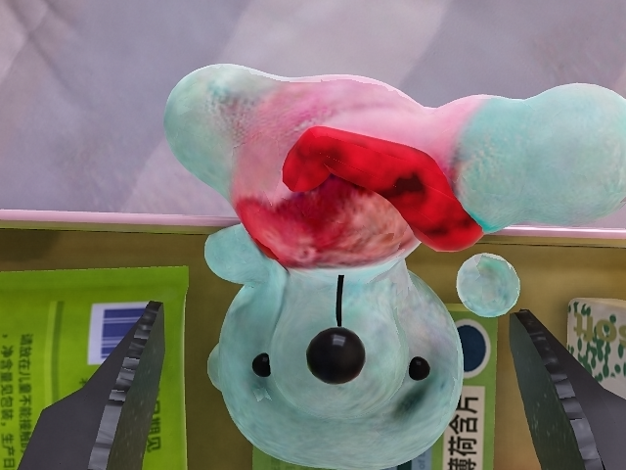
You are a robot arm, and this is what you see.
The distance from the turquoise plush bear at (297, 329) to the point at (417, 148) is 4 cm.
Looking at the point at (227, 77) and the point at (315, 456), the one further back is the point at (315, 456).
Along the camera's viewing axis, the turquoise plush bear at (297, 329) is 12 cm out.
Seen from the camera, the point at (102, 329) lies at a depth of 16 cm.
